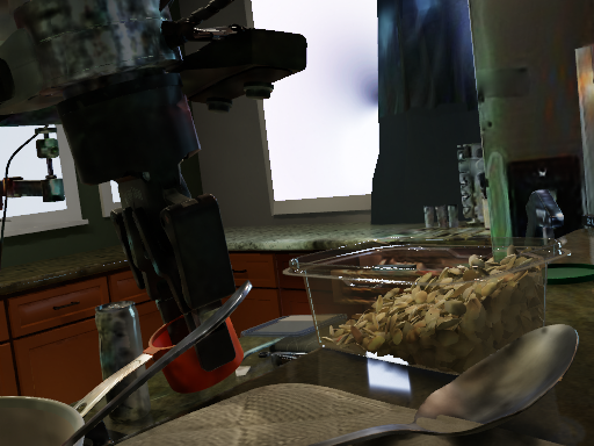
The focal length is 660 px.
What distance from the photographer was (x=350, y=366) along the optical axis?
1.504ft

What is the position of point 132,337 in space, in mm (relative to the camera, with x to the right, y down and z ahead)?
(-218, 152, 877)

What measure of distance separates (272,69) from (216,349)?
0.17 m

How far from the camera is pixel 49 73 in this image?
358mm

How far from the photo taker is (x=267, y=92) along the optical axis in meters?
0.40

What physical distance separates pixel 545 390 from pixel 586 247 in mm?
602

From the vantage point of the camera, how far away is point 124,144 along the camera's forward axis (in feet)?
1.20

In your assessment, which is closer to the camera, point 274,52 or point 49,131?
point 274,52

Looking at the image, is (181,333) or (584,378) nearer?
(584,378)

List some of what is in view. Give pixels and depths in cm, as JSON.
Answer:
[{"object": "spoon", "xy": [512, 386], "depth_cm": 33.3}]

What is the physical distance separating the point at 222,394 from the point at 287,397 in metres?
0.08

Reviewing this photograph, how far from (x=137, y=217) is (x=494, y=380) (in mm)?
217

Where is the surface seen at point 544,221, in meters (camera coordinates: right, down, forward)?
(0.402, -0.003, 1.073)

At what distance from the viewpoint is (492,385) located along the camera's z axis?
13.41 inches

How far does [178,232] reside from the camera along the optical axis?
344 millimetres

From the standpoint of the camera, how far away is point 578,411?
0.34 m

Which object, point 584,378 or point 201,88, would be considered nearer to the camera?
point 584,378

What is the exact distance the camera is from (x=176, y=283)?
37.9 centimetres
